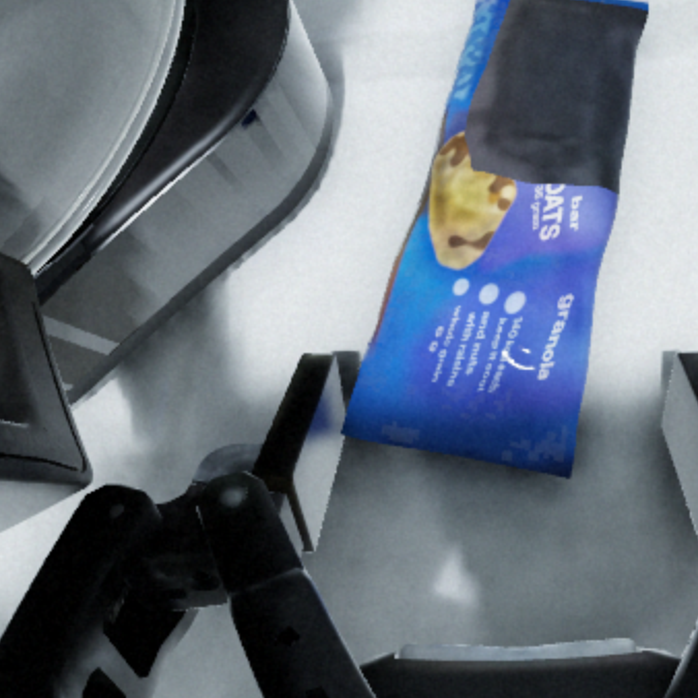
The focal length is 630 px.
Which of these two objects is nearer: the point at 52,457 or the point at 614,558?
the point at 52,457

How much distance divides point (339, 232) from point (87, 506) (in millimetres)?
92

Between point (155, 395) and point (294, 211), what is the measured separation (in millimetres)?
60

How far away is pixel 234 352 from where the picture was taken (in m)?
0.159

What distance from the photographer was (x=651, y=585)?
12.5cm

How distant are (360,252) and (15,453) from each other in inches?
3.86

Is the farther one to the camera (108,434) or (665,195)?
(108,434)

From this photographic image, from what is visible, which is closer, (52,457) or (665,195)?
(52,457)

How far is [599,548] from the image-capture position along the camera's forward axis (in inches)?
5.10

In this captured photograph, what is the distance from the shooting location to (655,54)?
14.6 cm

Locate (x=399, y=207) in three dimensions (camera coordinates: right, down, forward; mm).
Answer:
(12, -35, 155)

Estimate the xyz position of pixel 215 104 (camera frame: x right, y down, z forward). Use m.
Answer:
(-0.028, -0.047, 0.118)

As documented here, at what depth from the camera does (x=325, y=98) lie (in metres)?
0.152

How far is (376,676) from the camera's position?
0.071 meters

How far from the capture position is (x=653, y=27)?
0.147m

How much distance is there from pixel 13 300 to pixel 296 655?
0.237ft

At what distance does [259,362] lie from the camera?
156 millimetres
